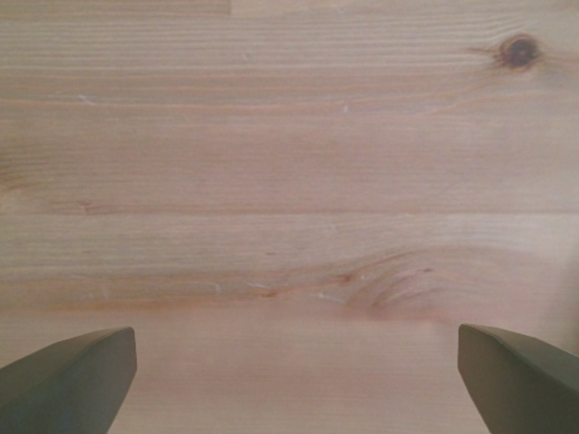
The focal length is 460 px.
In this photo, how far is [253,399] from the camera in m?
0.220

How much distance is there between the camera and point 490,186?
0.214 metres

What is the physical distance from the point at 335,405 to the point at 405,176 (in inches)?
4.49

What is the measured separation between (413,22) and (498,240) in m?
0.109

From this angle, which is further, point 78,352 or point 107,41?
point 107,41

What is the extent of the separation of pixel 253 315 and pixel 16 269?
118 mm

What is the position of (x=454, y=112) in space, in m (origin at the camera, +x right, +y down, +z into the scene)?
(0.077, -0.049, 0.214)

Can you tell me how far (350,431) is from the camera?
21.9 centimetres

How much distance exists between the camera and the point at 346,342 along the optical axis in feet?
0.715

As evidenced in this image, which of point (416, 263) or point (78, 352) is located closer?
point (78, 352)

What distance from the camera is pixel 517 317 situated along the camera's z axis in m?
0.215

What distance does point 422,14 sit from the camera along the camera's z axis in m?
0.214

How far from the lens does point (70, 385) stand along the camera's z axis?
0.085 meters

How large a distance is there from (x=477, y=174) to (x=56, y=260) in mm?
205

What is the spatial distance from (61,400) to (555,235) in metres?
0.212

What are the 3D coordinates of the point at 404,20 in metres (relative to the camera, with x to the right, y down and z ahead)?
(0.054, -0.092, 0.214)

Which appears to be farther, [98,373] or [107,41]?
[107,41]

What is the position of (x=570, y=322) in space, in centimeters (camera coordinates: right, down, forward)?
(13.1, 4.9, 21.4)

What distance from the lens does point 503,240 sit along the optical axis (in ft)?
0.703

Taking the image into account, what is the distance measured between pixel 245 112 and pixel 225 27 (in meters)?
0.042

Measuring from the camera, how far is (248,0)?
21.6 centimetres
